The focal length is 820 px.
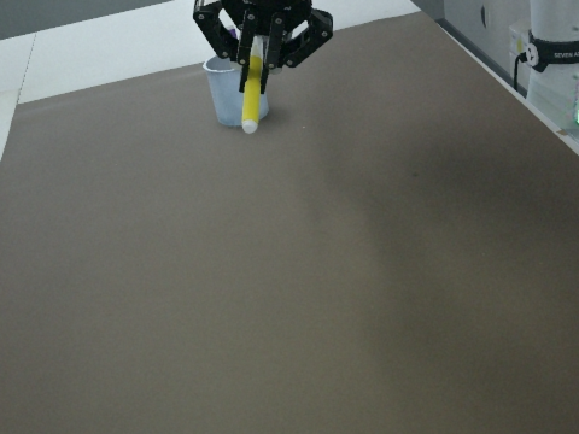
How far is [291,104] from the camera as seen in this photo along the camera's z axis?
4.360 ft

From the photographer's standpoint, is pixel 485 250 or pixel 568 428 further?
pixel 485 250

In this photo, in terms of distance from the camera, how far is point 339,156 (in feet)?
3.77

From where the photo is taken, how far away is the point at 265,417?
746 millimetres

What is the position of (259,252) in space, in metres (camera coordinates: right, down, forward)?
(-0.035, 0.043, 0.977)

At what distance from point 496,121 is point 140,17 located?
1.03 metres

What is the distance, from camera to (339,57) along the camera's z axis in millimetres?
1468

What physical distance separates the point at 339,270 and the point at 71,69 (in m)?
0.97

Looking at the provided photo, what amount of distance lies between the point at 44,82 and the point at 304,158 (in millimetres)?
718

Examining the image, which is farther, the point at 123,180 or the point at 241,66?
the point at 123,180

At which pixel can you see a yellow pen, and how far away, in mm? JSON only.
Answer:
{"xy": [252, 80], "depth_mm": 805}

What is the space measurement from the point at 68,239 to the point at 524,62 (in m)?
1.79

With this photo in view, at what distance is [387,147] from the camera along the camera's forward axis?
3.761 feet

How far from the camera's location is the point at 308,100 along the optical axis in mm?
1330

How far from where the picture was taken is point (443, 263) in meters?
0.90

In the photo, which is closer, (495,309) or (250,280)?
(495,309)

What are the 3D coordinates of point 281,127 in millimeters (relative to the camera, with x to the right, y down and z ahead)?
(-12, -139, 1262)

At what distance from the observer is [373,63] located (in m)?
1.42
